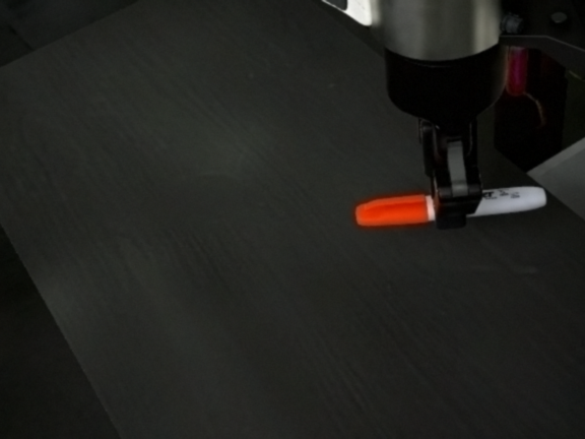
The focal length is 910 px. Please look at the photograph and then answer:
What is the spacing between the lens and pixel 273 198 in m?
0.782

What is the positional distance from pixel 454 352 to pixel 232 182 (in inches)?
10.07

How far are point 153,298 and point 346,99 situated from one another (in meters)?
0.269

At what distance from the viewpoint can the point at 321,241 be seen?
29.28 inches

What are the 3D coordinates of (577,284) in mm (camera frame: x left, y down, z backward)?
(-211, 48, -683)

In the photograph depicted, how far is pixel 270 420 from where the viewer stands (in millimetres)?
643

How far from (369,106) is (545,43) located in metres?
0.343

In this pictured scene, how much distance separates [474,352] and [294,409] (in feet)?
0.445

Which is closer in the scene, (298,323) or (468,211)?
(468,211)

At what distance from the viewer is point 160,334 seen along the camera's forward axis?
70.4 cm

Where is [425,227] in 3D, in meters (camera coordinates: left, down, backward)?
(-0.107, 0.006, -0.739)

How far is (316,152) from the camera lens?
811 mm

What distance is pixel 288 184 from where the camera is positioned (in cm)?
79.1

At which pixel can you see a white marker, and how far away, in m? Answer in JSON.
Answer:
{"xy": [520, 199], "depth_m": 0.662}

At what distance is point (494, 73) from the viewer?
0.541 metres

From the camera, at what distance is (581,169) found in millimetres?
856

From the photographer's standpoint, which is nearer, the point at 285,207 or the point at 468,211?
the point at 468,211

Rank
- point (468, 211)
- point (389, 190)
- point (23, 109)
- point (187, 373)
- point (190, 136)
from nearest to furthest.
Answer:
point (468, 211), point (187, 373), point (389, 190), point (190, 136), point (23, 109)
